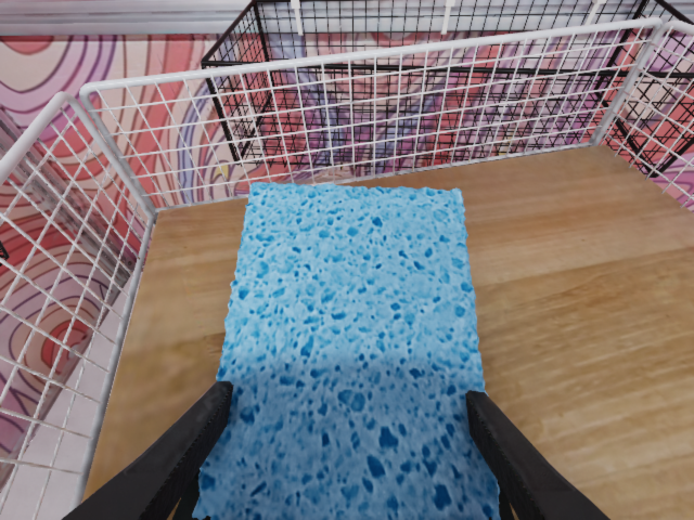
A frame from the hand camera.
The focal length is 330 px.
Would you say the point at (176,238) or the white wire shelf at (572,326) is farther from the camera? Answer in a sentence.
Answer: The point at (176,238) is farther.
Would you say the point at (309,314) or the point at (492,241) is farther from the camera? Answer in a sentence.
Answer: The point at (492,241) is farther.
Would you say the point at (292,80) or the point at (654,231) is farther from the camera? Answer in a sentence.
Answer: The point at (292,80) is farther.
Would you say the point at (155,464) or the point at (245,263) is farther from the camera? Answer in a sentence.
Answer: The point at (245,263) is farther.
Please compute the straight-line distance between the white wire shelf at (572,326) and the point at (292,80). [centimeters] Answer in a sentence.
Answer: My estimate is 41.4 centimeters.
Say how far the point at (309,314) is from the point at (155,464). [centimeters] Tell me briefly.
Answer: Straight line: 4.8 centimeters.
